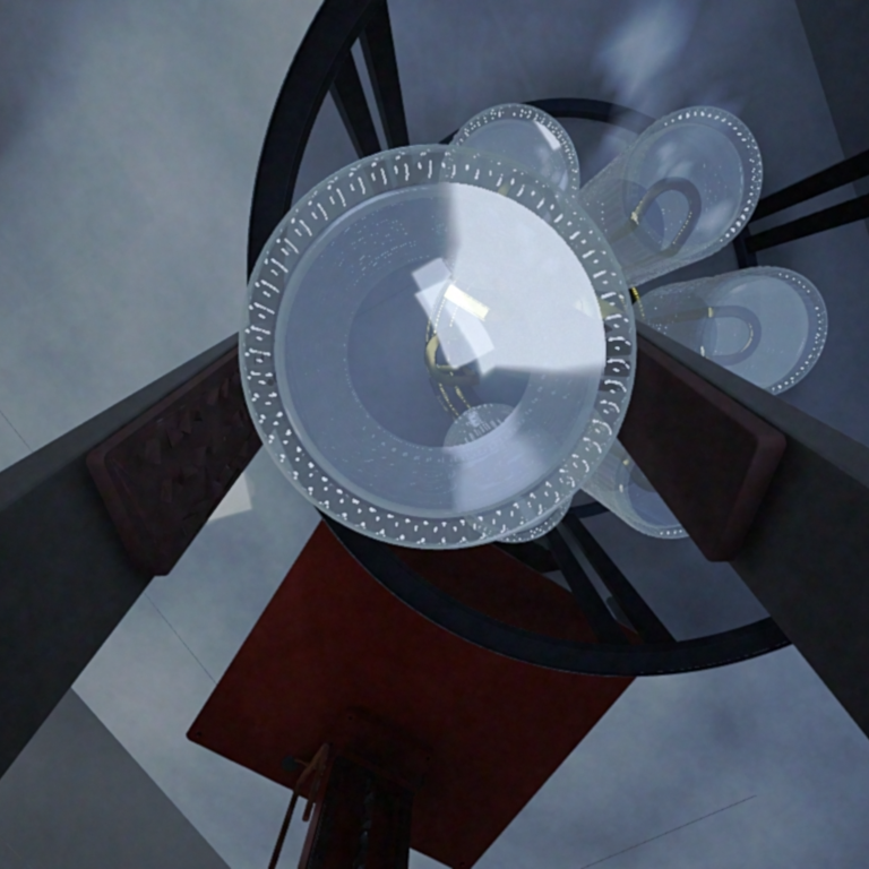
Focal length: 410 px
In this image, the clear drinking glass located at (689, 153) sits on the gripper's right.
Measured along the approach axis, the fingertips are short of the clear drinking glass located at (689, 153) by 6.0 inches.
